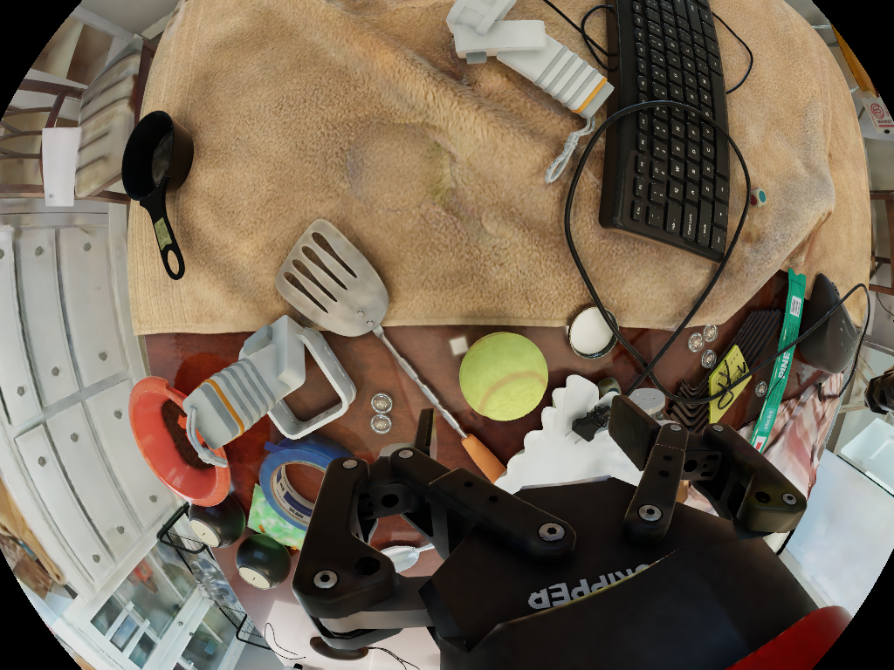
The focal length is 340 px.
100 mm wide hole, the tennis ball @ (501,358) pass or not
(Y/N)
Y
